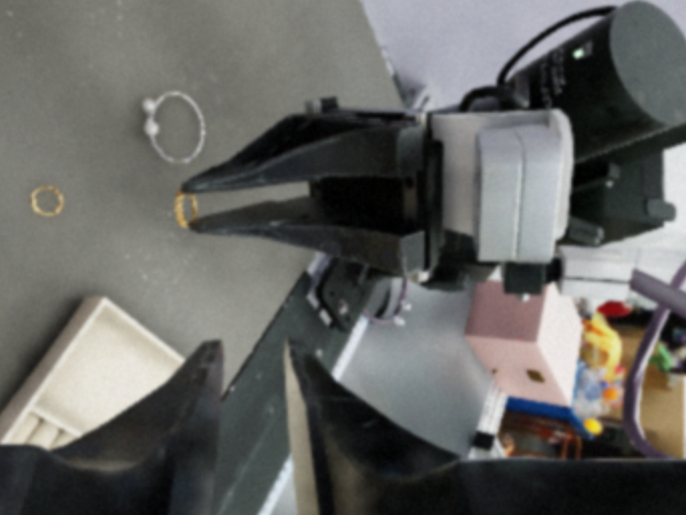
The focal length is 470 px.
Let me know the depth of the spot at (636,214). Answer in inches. Close to 12.4 in.
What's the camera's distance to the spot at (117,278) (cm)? Roughly 32.5 cm.
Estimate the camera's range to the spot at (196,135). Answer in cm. About 39.0 cm.
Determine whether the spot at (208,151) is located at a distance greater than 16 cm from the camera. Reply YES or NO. YES
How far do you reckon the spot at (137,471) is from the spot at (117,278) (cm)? Roughly 31.1 cm.
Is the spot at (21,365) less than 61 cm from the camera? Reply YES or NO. YES
